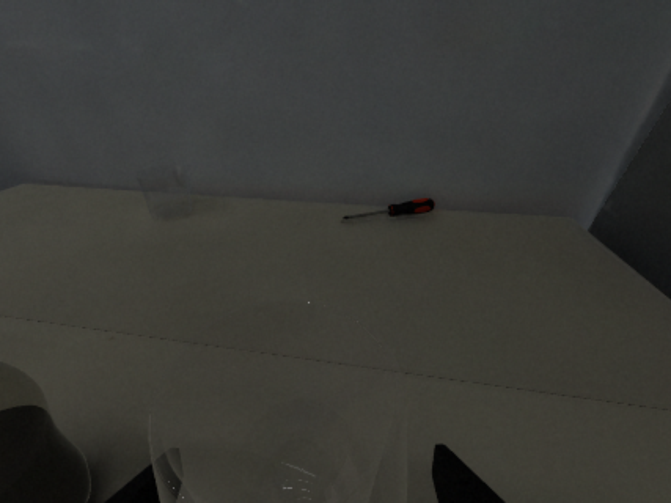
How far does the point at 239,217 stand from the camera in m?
0.566

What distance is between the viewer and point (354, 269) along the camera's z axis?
42.7 cm

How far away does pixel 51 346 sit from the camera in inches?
11.67

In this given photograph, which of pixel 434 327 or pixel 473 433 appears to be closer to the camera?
pixel 473 433

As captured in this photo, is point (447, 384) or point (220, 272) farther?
point (220, 272)

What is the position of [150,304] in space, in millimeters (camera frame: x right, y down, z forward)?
(-218, 62, 354)

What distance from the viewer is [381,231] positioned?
527 mm

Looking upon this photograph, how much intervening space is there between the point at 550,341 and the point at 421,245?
0.689 feet

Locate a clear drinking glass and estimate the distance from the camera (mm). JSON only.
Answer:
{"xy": [156, 187], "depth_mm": 516}

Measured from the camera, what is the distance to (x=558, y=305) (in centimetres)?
37.2

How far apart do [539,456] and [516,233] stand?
15.14 inches

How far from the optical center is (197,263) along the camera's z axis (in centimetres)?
43.1

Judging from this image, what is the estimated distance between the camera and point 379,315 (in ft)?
1.146

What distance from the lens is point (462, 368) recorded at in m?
0.291

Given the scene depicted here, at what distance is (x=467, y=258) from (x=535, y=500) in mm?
302

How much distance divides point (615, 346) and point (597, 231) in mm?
369

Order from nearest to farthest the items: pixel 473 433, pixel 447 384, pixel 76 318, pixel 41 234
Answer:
pixel 473 433 < pixel 447 384 < pixel 76 318 < pixel 41 234

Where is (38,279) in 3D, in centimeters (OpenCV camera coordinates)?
(-39.0, 3.6, 39.0)
